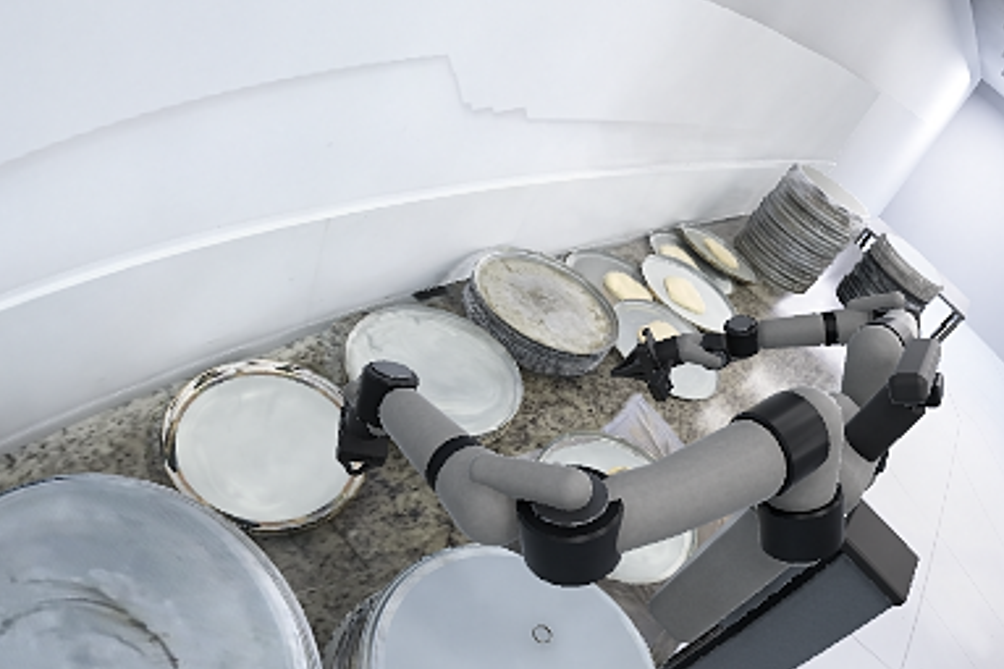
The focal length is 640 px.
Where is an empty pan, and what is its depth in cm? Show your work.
Pixel: (580, 316)
Edge pixels: (474, 265), (618, 337)
Size in pixels = sqrt((618 - 474)^2 + (337 - 265)^2) = 161 px
True size: about 36.9 cm
Distance from the camera = focal length * true size / size in pixels = 640 * 36.9 / 161 = 146.7 cm
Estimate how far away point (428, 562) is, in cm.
71.4
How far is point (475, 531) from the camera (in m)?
0.528
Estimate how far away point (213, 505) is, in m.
0.847
